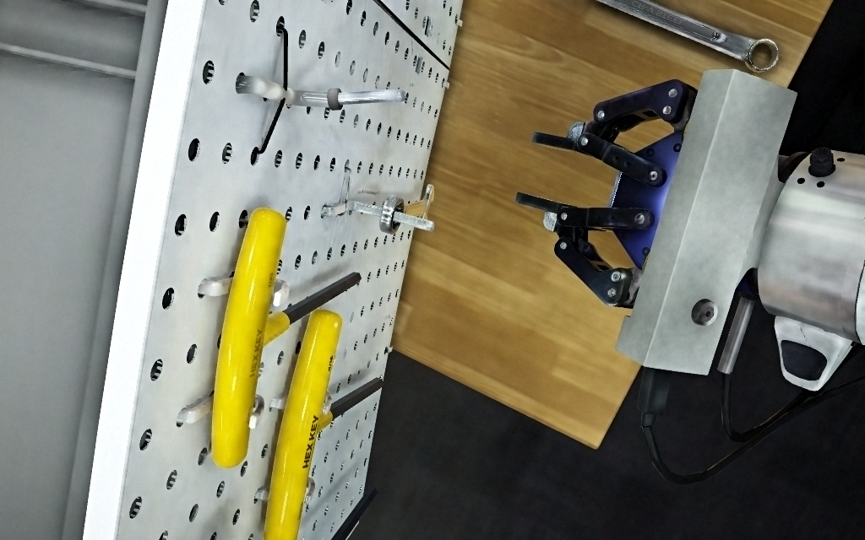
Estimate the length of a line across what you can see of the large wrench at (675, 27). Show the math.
Real size ≈ 13.0 cm
Edges: (615, 8), (777, 60)
Size in the image = √((777 − 615)² + (60 − 8)²) = 170 px
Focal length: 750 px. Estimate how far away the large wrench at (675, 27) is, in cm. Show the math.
Depth = focal length × real size / size in the image = 750 × 13.0 / 170 = 57.4 cm
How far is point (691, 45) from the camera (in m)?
0.585
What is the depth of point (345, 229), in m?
0.443
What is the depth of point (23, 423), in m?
0.278
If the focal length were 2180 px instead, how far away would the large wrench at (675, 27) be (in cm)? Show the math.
Depth = focal length × real size / size in the image = 2180 × 13.0 / 170 = 166.7 cm
